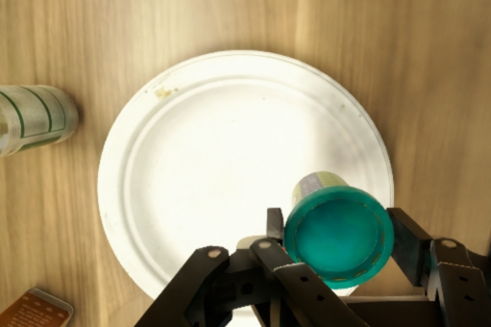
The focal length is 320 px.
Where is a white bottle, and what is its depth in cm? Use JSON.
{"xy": [0, 116], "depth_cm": 16.8}
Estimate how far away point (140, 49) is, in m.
0.225
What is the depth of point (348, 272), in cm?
15.5
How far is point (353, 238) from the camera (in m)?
0.151
